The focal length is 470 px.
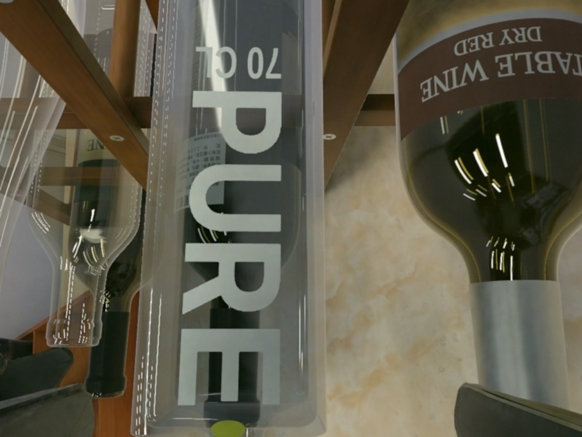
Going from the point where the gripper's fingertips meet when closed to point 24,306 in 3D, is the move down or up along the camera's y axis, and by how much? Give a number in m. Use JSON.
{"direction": "down", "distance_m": 0.086}

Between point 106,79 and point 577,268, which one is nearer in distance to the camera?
point 106,79

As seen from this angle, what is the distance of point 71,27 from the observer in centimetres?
15.5

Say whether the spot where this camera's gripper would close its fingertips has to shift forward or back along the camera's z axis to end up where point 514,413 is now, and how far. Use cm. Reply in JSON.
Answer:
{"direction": "back", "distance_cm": 2.7}

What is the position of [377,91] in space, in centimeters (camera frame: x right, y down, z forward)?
(5.9, -8.6, 32.1)

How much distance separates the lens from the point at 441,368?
0.844 feet

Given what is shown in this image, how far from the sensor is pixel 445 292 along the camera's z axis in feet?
0.862

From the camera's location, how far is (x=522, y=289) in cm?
15.2

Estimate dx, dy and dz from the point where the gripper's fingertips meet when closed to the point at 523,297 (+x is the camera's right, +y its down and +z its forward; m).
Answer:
(0.078, -0.011, 0.039)

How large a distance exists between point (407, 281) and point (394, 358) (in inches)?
1.81

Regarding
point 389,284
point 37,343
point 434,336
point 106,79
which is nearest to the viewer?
point 106,79

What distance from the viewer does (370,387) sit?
286mm

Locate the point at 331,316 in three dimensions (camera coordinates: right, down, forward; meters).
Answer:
(0.027, 0.066, 0.316)

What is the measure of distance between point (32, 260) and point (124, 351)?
0.409m

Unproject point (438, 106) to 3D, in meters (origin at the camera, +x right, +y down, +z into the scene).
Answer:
(0.049, -0.037, 0.156)

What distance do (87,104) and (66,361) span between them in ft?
0.660

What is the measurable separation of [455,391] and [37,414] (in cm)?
21.7

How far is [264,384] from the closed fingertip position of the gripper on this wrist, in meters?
0.031

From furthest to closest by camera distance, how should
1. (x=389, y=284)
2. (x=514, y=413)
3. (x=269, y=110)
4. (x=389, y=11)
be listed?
1. (x=389, y=284)
2. (x=269, y=110)
3. (x=389, y=11)
4. (x=514, y=413)

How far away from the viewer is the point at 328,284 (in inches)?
12.70

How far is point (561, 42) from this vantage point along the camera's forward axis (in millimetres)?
146

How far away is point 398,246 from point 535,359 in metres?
0.145

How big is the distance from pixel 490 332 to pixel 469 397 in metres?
0.055

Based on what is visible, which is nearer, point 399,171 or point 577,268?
point 577,268

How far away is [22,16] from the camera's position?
0.140 meters

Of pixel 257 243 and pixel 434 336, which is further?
pixel 434 336

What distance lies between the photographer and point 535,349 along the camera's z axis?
0.148m
